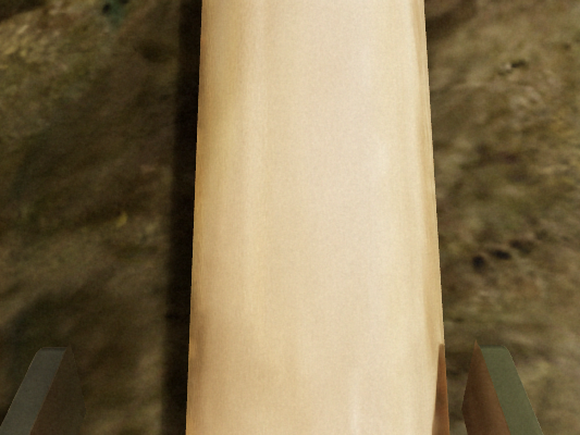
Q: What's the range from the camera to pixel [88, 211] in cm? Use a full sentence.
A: Seen from the camera, pixel [88, 211] lies at a depth of 21.8 centimeters.
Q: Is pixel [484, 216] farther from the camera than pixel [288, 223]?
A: Yes
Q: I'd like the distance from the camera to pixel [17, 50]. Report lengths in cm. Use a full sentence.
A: The depth of pixel [17, 50] is 24.0 centimeters.
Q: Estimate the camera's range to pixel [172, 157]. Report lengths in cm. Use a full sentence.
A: In this image, the depth of pixel [172, 157] is roughly 21.7 centimeters.
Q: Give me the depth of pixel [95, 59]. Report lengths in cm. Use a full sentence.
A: Pixel [95, 59] sits 23.3 centimeters from the camera.
